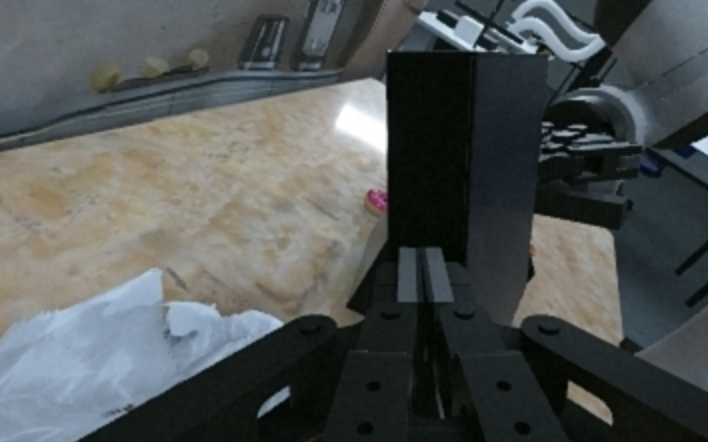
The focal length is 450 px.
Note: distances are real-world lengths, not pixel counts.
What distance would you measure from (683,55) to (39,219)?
59.7 cm

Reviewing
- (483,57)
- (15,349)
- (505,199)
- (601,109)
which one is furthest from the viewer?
(601,109)

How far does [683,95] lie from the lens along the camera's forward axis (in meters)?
0.373

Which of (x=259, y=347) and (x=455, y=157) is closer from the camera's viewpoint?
(x=259, y=347)

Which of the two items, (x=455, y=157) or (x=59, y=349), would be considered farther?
(x=59, y=349)

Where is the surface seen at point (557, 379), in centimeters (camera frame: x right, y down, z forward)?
(4.5, 3.4, 9.4)

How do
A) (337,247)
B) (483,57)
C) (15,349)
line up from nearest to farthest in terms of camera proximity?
(483,57) → (15,349) → (337,247)

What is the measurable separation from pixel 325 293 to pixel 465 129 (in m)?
0.393

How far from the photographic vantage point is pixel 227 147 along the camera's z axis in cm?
64.5

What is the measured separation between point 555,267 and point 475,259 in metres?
0.717

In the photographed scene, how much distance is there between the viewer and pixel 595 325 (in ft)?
2.256

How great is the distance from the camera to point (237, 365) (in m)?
0.093

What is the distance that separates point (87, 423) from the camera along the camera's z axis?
296 millimetres

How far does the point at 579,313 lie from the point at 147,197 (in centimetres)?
64.3

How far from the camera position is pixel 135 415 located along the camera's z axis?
3.23 inches

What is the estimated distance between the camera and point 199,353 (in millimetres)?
372

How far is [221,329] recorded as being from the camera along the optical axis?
39.5 centimetres

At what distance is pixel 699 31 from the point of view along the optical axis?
13.96 inches

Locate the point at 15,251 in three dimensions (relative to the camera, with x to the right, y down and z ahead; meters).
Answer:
(-0.272, 0.022, 0.401)

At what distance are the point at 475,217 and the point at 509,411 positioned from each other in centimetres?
8.5

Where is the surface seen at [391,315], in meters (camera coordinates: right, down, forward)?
(0.010, 0.021, 0.103)

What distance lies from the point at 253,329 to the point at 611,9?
17.55 inches

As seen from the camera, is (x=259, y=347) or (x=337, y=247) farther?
(x=337, y=247)
